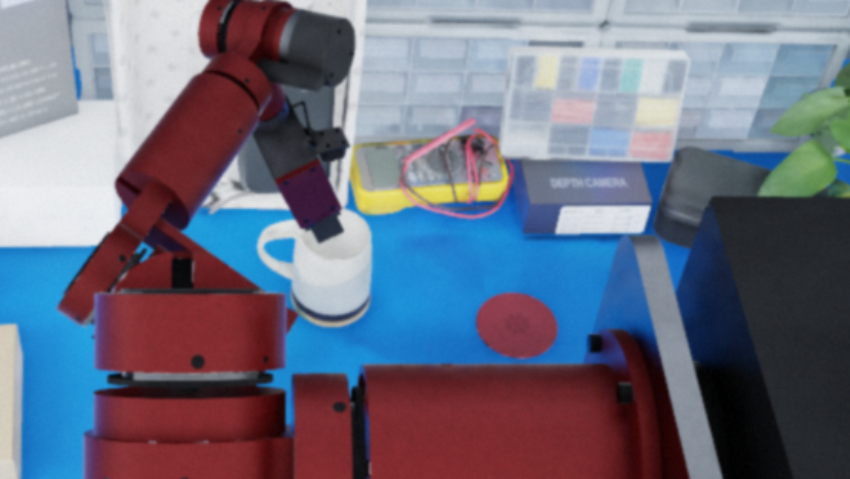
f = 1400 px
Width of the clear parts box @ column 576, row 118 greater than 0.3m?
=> No
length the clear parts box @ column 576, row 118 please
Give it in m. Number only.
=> 0.2
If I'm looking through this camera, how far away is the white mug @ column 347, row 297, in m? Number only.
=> 1.4
